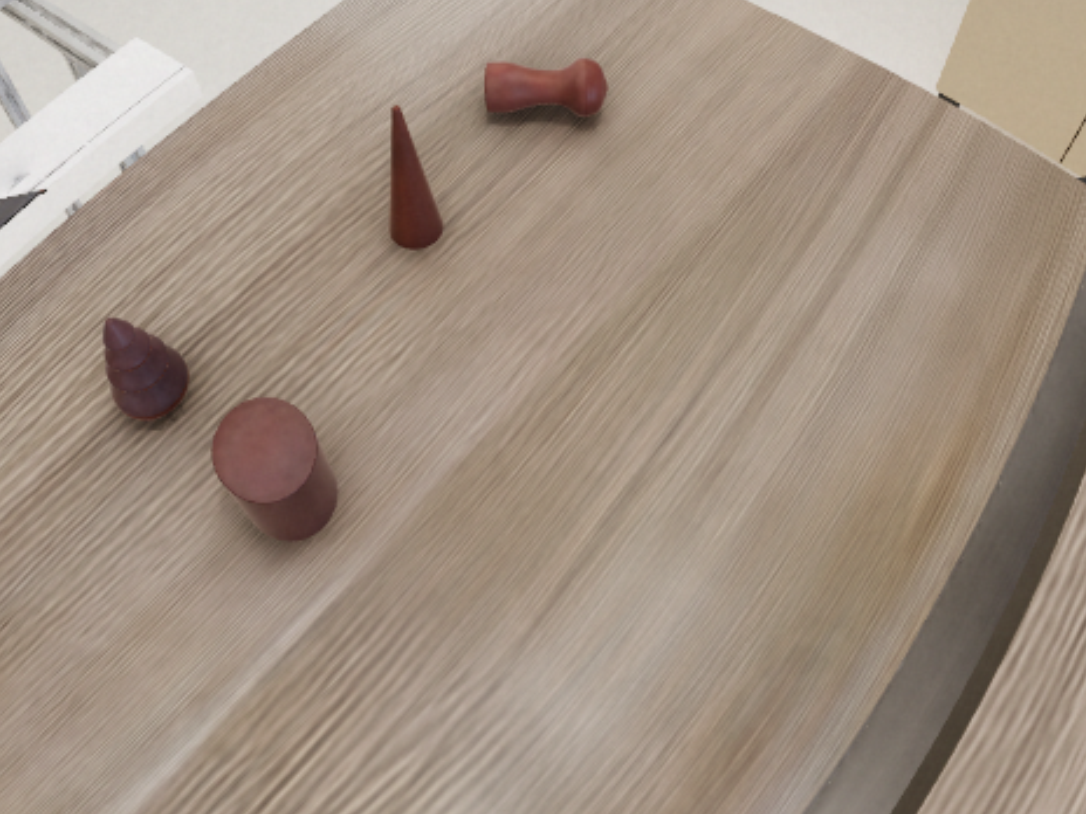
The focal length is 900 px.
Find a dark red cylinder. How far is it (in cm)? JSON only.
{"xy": [296, 478], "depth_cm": 29.1}
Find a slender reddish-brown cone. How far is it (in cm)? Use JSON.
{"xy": [417, 216], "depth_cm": 37.3}
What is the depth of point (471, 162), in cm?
41.2
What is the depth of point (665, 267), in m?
0.371
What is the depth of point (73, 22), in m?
0.560
